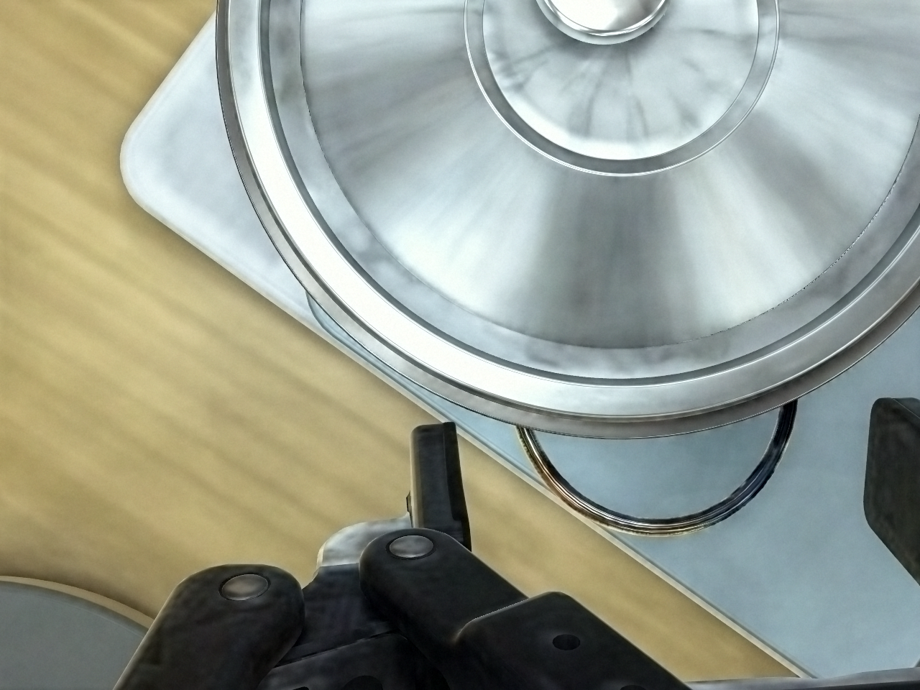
**How far is the spot at (49, 472) displaced sideways from the gripper fingers?**
My estimate is 0.123 metres to the left.

**Distance from the jaw tips to the spot at (49, 472) along the approach axis?**
0.065 metres ahead.

**depth of the spot at (330, 381)**
Looks like 0.240 metres.

**Camera-to-spot at (65, 448) range?**
It's 0.239 metres away.

**How much left-right adjustment before the fingers are lined up with the spot at (330, 381)?**
Around 0.059 metres to the left.

